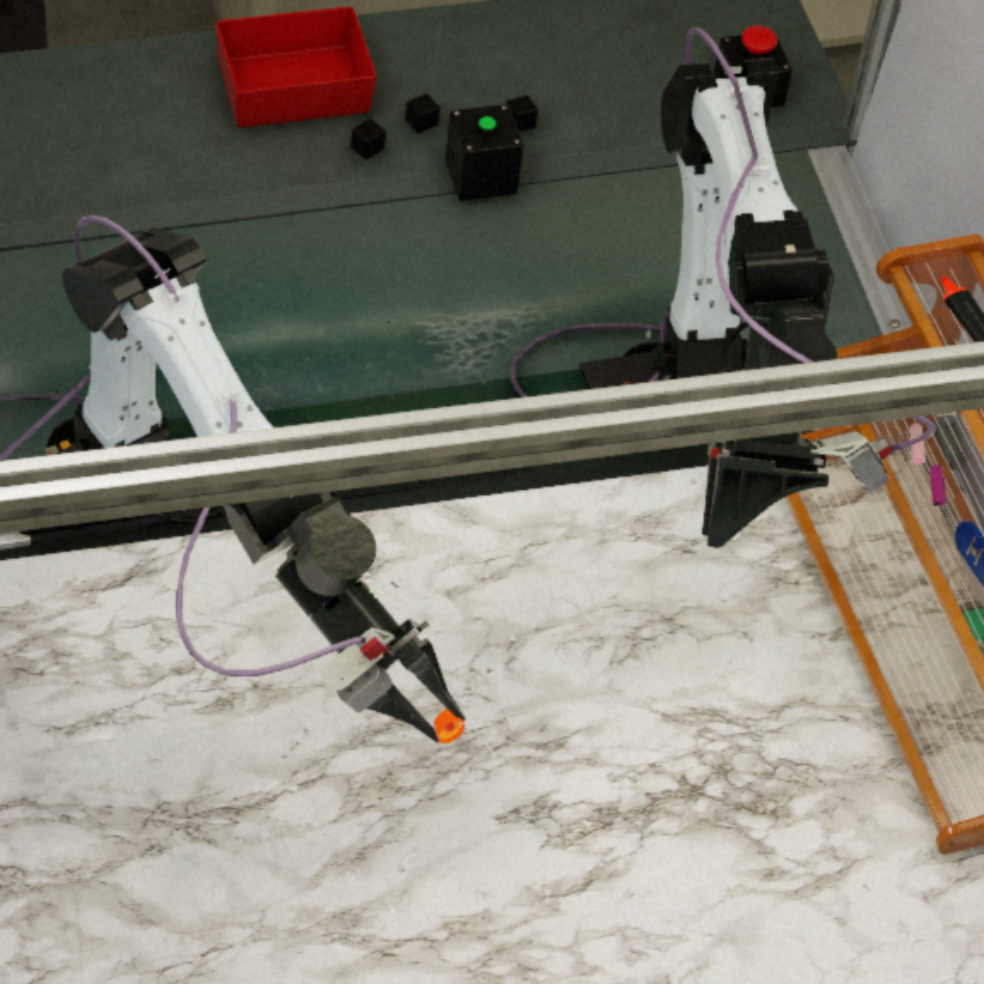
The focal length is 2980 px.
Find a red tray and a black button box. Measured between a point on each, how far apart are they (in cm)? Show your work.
Red tray: pixel (303, 70), depth ≈ 340.4 cm
Black button box: pixel (482, 164), depth ≈ 326.4 cm
Difference across the image ≈ 24.0 cm
Depth difference = 340.4 - 326.4 = 14.0 cm
Total distance = √(difference across the image² + depth difference²) = √(24.0² + 14.0²) = 27.8 cm
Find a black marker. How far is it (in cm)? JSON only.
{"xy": [959, 296], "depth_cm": 285.3}
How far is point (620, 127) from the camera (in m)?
3.403
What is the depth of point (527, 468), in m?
3.077
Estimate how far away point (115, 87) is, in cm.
336.3
